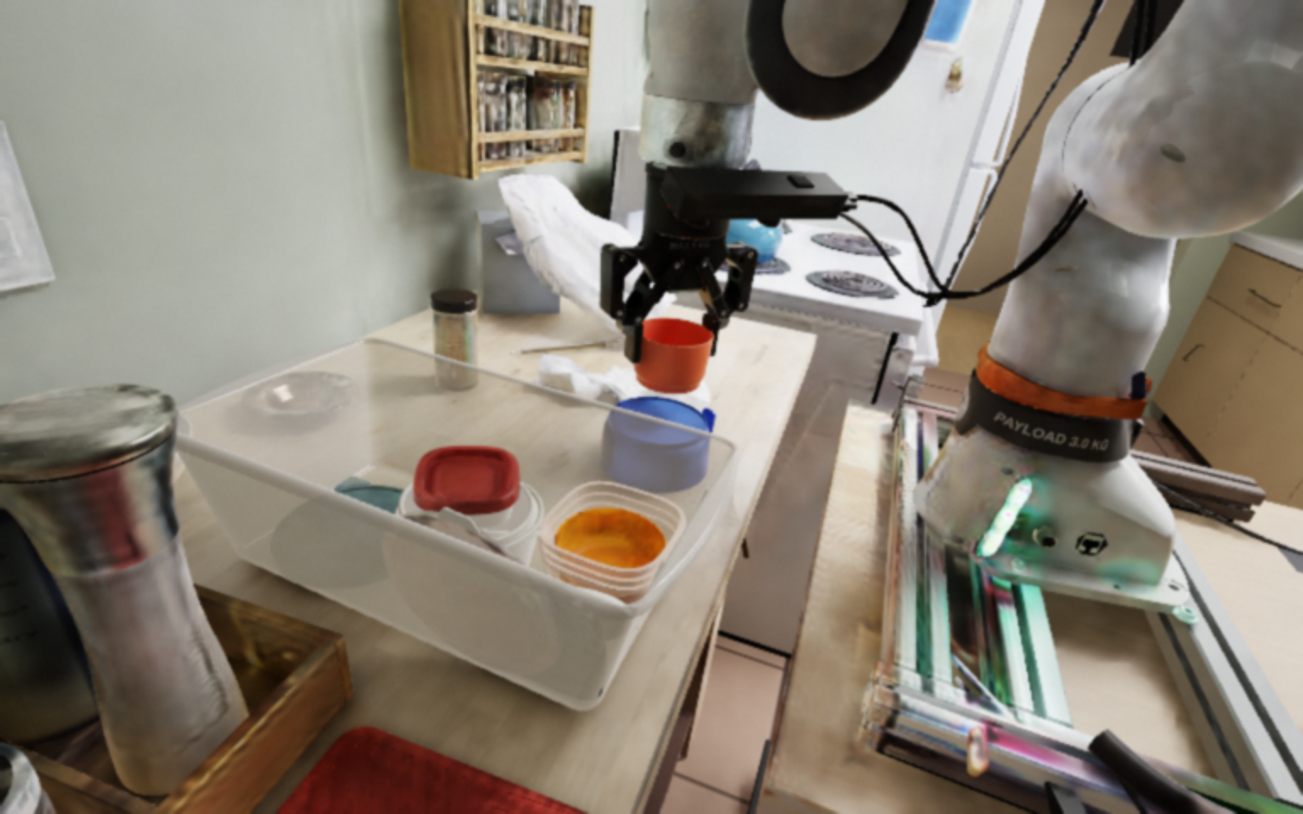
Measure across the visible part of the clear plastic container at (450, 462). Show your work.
Real size ≈ 19.6 cm
Opposite edges: (379, 620), (492, 371)
Apparent size = √((492 - 379)² + (620 - 371)²) = 273 px
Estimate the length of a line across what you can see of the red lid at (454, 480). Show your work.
Real size ≈ 6.5 cm
Opposite edges: (413, 480), (520, 480)
Apparent size = 520 - 413 = 107 px
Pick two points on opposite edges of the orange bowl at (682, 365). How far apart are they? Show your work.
Real size ≈ 6.2 cm
Opposite edges: (641, 349), (707, 364)
Apparent size = √((707 - 641)² + (364 - 349)²) = 68 px
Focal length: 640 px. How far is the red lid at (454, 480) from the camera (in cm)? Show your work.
Depth = focal length · real size / apparent size = 640 · 6.5 / 107 = 38.9 cm
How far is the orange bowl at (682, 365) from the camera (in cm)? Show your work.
Depth = focal length · real size / apparent size = 640 · 6.2 / 68 = 58.4 cm
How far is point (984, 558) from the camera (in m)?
0.535
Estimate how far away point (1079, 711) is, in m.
0.473
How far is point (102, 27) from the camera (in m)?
0.484
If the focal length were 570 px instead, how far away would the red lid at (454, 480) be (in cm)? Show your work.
Depth = focal length · real size / apparent size = 570 · 6.5 / 107 = 34.6 cm
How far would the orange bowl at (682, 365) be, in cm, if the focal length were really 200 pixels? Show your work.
Depth = focal length · real size / apparent size = 200 · 6.2 / 68 = 18.2 cm
